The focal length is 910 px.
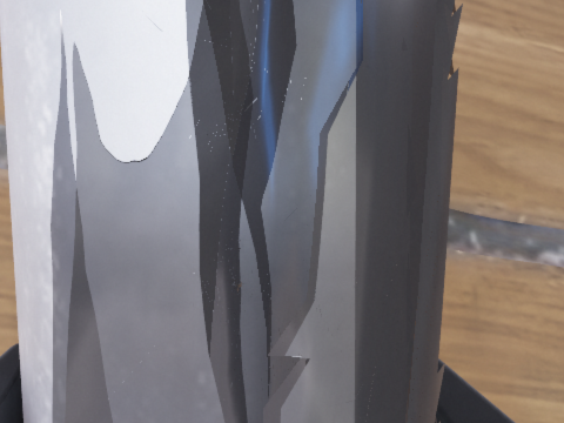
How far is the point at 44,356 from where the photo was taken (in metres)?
0.092

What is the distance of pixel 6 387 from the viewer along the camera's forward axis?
9.8cm

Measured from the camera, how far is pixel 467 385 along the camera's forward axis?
0.100 metres

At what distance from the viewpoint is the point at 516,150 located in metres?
0.367

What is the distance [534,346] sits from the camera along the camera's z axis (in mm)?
329

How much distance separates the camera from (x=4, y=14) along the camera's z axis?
0.301ft

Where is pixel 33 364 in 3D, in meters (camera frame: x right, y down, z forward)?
(-0.026, 0.016, 0.094)

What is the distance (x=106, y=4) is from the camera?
0.081 meters

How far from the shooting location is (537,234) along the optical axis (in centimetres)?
35.1

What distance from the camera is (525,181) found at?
0.361 metres
